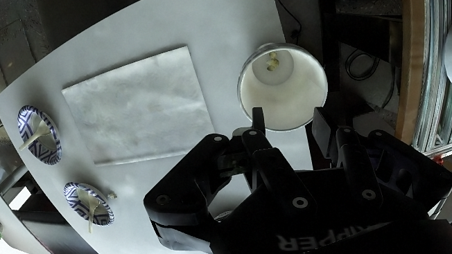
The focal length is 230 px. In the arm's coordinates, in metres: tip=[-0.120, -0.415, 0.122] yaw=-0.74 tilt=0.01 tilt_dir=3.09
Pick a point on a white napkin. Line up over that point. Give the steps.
White napkin: at (129, 114)
Where the gripper would land: (270, 69)
Offset right in the image: about -0.238 m
Offset up in the image: about -0.087 m
Image right, in the arm's axes = (cos(yaw), sin(yaw)) = (cos(-0.74), sin(-0.74)) = (0.738, -0.674)
Image up, in the arm's axes = (-sin(yaw), cos(yaw)) = (0.674, 0.738)
Move = offset right * image right + offset up * image up = -0.238 * (0.738, -0.674) + (-0.087) * (0.674, 0.738) = (-0.234, 0.096) m
New position = tip + move = (-0.120, -0.415) + (-0.234, 0.096) = (-0.354, -0.319) m
Distance to move = sqrt((-0.234)^2 + 0.096^2) = 0.253 m
Already lined up (within 0.02 m)? 0.253 >= 0.02, so no
